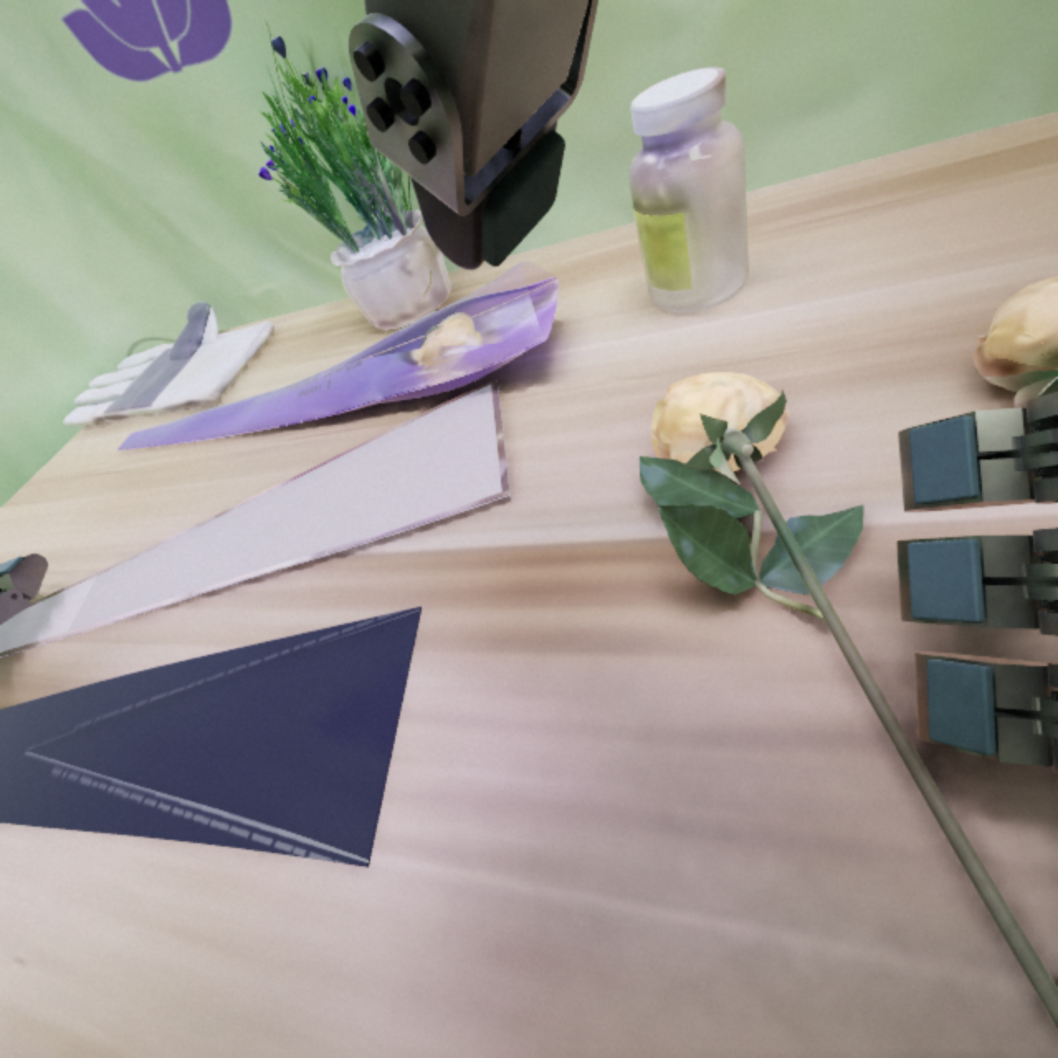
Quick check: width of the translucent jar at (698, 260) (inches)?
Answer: 2.5 in, roughly.
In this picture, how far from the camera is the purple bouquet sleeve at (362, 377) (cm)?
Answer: The purple bouquet sleeve at (362, 377) sits about 40.1 cm away.
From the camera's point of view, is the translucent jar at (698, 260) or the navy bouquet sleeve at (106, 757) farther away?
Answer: The translucent jar is further away.
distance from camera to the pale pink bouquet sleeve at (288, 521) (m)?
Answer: About 0.351 m from the camera.
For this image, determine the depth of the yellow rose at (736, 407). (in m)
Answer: It's about 0.248 m away.
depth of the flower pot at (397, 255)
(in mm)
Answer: That's 455 mm.
